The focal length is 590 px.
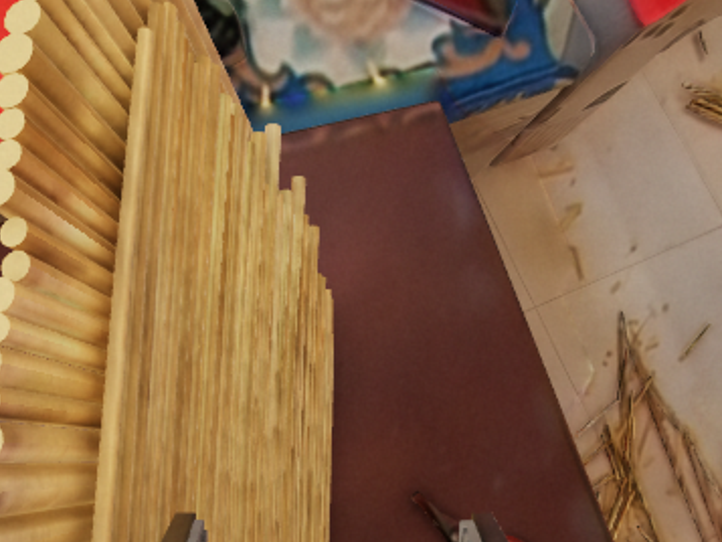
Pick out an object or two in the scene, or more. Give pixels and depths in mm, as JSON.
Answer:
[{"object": "dark red phone", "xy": [490, 3], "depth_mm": 766}]

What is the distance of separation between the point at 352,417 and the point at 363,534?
0.345 feet

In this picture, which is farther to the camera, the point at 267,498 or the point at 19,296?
the point at 267,498

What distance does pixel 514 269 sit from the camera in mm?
1153

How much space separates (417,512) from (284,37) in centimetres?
54.2

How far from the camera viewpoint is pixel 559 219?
3.956ft

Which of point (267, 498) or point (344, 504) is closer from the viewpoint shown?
point (267, 498)

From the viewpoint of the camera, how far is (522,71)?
2.532 feet

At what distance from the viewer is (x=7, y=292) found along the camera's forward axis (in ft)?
0.507

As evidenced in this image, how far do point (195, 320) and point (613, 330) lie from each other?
42.37 inches

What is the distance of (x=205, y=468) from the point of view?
0.828ft

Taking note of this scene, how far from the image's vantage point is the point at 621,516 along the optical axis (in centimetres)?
107.4

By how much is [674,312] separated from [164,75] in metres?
1.212

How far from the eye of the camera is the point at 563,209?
3.984ft

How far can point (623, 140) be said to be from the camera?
4.248 ft

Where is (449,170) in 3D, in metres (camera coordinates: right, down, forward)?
(0.095, -0.111, 0.664)

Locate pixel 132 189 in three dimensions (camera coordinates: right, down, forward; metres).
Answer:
(-0.083, -0.029, 0.207)
